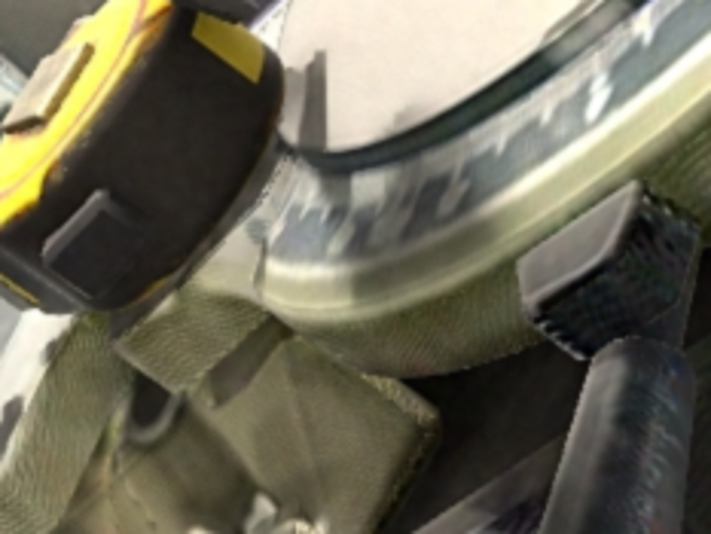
farther from camera (pixel (605, 62) vs pixel (541, 401)):
Pixel (541, 401).
more distant: pixel (382, 221) or pixel (147, 450):
Pixel (147, 450).
d(pixel (331, 16), pixel (605, 62)):
15.3 cm.
pixel (147, 450) / pixel (541, 401) distance:
9.7 cm.
pixel (331, 16) depth beyond pixel (663, 65):
16.0 cm.
measured depth of pixel (175, 422):
67.2 cm.
